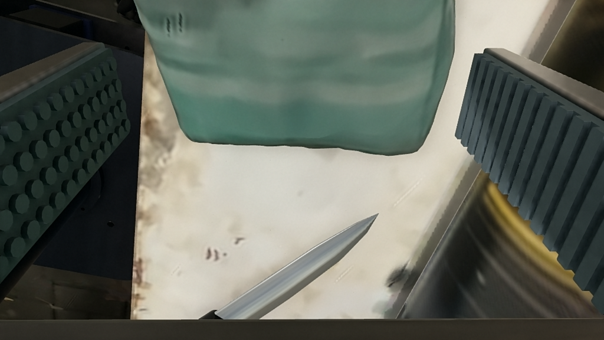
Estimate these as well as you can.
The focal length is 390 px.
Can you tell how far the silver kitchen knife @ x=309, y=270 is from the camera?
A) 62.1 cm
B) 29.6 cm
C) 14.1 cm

B)

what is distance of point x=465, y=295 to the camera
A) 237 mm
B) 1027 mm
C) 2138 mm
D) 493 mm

A)

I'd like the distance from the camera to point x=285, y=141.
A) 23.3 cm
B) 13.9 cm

A)

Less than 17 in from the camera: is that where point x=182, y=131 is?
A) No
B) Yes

B)

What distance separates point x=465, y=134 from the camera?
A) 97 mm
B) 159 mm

A)

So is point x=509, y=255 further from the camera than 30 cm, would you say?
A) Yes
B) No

B)

